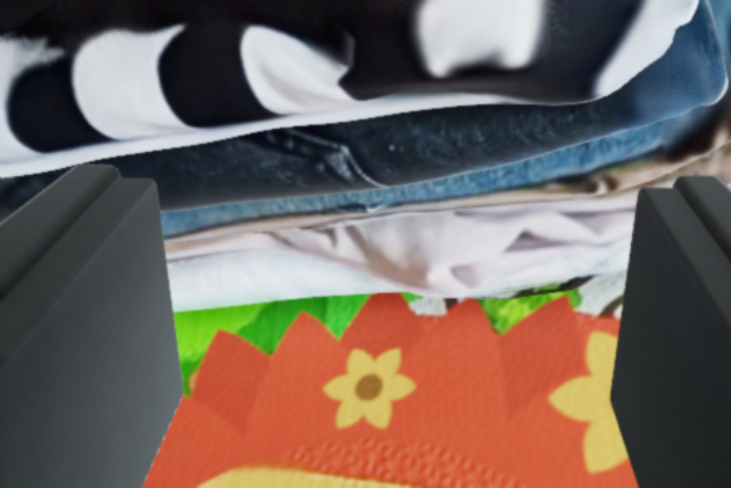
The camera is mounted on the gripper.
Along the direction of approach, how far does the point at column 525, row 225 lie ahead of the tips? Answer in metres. 0.18 m
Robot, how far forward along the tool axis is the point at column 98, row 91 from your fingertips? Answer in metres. 0.16 m
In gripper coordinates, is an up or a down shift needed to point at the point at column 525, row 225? down
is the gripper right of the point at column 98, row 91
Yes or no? yes
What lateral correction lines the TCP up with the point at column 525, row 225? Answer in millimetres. 34 mm to the right
